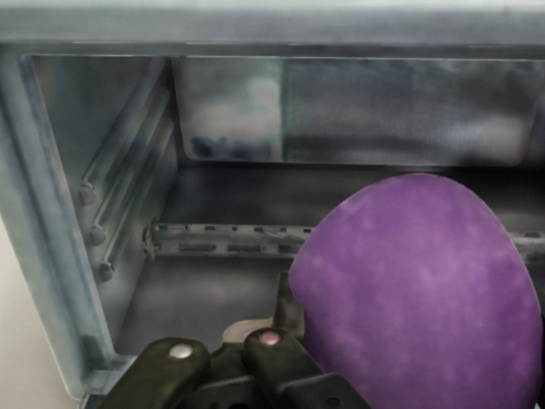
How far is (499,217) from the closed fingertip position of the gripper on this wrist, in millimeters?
187

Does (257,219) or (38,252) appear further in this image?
(257,219)

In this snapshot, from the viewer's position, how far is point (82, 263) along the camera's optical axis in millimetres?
212

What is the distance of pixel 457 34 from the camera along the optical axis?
0.467ft

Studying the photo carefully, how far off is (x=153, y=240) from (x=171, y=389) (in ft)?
0.658

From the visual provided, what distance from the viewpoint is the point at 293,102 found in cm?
33.8

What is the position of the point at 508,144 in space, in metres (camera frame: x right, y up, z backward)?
(0.146, 0.037, -0.347)

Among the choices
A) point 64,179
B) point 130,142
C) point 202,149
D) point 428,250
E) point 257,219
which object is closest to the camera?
point 428,250

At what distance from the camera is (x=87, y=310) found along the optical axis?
0.222 m

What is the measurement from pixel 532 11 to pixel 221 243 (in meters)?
0.195

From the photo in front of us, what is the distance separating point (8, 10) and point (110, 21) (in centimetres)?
2.6

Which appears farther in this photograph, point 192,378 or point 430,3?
point 430,3

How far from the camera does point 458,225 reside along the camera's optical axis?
0.136 meters

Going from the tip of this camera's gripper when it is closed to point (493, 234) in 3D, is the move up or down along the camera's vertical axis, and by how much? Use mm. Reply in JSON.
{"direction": "up", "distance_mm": 20}

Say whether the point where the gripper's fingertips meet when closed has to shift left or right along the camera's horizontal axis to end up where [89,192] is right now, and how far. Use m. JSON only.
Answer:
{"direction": "left", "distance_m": 0.107}

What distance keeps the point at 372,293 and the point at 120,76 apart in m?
0.180

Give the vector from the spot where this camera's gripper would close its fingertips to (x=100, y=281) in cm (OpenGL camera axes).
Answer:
(-11.0, -0.5, -7.0)

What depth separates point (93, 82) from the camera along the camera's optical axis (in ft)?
0.747

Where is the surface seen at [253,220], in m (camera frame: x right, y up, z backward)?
(-0.011, -0.009, -0.331)

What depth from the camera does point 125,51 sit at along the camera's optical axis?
0.520 ft

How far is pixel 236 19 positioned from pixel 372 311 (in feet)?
0.261

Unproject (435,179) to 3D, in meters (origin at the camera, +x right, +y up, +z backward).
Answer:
(0.045, 0.007, -0.156)

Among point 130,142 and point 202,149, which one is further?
point 202,149

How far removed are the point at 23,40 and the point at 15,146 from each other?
4.1cm

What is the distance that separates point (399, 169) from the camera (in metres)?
0.370

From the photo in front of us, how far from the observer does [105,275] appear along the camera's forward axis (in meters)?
0.239

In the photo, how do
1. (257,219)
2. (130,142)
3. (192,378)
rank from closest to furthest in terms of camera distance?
(192,378)
(130,142)
(257,219)
